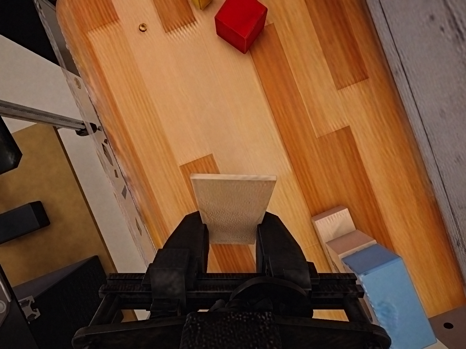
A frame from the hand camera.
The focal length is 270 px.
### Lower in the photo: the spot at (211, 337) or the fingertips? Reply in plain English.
In the photo, the spot at (211, 337) appears lower than the fingertips.

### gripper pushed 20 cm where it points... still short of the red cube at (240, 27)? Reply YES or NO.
NO

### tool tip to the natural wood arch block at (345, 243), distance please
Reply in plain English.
The natural wood arch block at (345, 243) is located 10.9 cm from the end effector's fingertips.

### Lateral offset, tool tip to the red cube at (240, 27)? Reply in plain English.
Compared with the fingertips, the red cube at (240, 27) sits off to the side by 0.6 cm right.

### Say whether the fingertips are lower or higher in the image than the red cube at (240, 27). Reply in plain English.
In the image, the fingertips appear lower than the red cube at (240, 27).

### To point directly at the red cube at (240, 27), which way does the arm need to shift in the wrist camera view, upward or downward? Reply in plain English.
Going by the hand-eye camera, the hand must shift toward the red cube at (240, 27) up.

